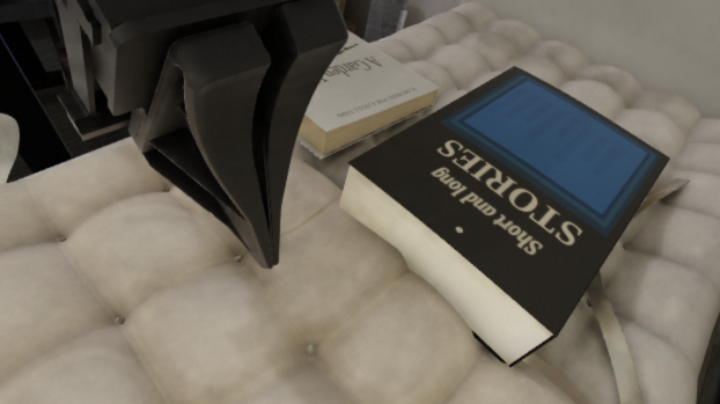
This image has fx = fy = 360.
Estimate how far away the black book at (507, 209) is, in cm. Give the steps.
Real size ≈ 13.8 cm
Endpoints: (392, 136), (599, 268)
Size in pixels = √((599 − 392)² + (268 − 136)²) = 246 px
Distance from the camera = focal length × real size ÷ size in pixels = 360 × 13.8 ÷ 246 = 20.2 cm
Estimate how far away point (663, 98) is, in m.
0.400
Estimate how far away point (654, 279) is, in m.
0.240
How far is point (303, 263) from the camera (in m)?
0.222
